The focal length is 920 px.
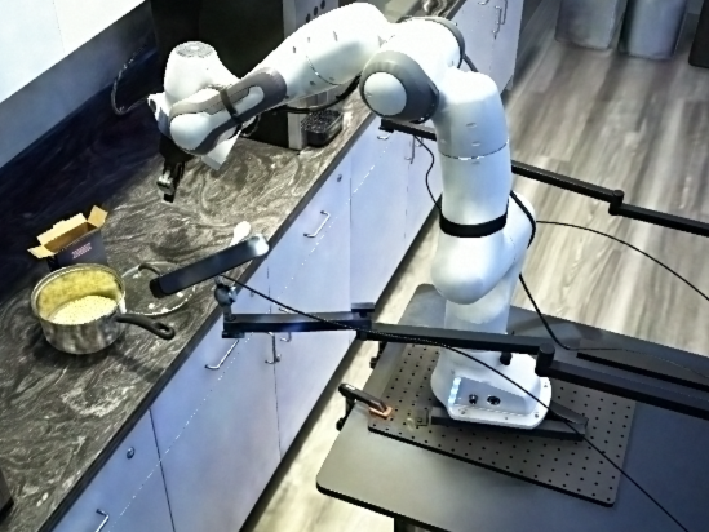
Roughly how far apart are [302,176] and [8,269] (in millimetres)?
707

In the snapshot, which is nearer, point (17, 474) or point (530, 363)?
point (17, 474)

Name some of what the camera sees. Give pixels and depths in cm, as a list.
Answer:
- silver pot (71, 284): 180.3 cm
- cabinet (240, 460): 222.7 cm

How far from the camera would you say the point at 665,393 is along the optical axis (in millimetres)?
1236

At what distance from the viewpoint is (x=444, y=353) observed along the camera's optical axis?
5.455 feet

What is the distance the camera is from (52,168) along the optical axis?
218.2 centimetres

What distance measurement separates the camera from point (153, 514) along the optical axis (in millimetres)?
1839

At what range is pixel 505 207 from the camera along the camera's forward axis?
1.45 m

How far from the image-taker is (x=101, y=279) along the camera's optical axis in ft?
5.91

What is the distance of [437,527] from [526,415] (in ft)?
0.88

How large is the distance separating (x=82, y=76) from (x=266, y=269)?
685 mm

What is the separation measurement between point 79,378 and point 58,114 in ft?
2.57

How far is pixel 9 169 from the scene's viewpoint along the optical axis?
2.04 m

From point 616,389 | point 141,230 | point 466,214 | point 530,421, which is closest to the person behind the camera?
point 616,389

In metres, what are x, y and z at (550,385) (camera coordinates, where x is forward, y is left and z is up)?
(1.803, -0.383, -0.233)

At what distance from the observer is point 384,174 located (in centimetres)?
273.7

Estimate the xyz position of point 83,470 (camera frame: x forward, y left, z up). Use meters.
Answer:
(1.528, 0.456, -0.344)

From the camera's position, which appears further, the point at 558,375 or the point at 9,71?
the point at 9,71
